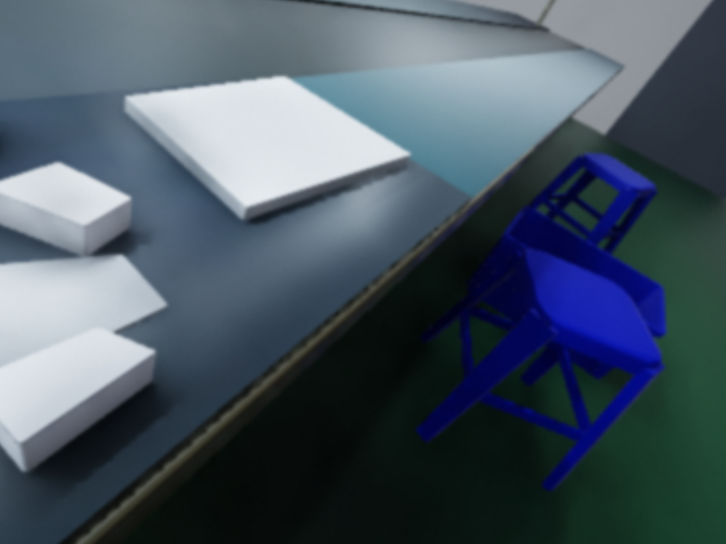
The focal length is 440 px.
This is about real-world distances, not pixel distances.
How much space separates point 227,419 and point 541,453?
1330 millimetres

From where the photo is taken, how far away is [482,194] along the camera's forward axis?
544 mm

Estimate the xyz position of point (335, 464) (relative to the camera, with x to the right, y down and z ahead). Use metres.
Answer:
(-0.068, 0.450, 1.017)

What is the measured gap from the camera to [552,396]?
1.534 metres

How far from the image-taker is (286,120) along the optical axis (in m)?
0.449

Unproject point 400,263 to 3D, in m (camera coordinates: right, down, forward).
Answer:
(0.028, -0.007, 0.363)

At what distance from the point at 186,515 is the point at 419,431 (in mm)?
611

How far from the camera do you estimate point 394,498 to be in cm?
101.9

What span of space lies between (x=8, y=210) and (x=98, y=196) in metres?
0.045

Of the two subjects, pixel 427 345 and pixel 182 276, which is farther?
pixel 427 345

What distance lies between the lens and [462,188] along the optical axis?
534 millimetres

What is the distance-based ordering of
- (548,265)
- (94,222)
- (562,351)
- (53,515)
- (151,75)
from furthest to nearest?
1. (562,351)
2. (548,265)
3. (151,75)
4. (94,222)
5. (53,515)

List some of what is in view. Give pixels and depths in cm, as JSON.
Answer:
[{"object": "white board", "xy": [253, 147], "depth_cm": 37.9}, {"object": "white block", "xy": [77, 208], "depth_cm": 22.7}]

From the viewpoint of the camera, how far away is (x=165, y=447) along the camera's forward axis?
17.7 centimetres

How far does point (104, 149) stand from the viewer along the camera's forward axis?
0.313 meters

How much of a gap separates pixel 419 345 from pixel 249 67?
105.5 cm

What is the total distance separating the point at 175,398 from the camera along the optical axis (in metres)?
0.195

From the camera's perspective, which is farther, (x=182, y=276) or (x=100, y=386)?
(x=182, y=276)
